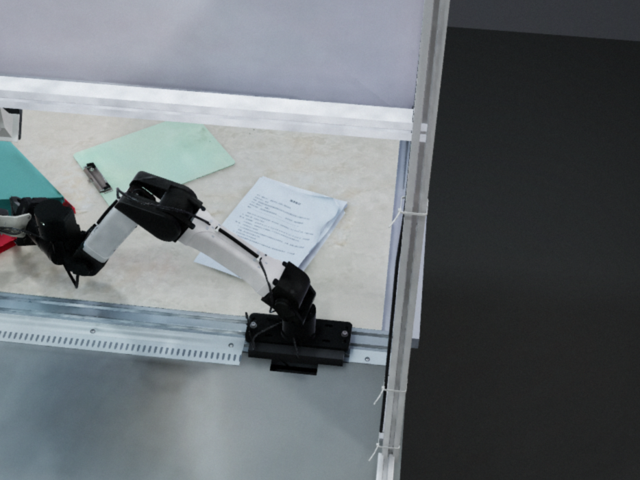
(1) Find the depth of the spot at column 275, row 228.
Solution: around 2.40 meters
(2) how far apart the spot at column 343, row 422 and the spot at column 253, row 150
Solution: around 0.80 meters
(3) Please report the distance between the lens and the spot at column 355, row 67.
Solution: around 2.68 meters
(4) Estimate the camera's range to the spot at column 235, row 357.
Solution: around 2.15 meters
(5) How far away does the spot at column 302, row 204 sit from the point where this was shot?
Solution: around 2.46 meters
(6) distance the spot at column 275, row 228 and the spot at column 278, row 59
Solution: around 0.50 meters
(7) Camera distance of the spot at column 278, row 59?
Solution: around 2.69 meters
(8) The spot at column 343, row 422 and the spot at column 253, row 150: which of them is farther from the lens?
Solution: the spot at column 253, row 150
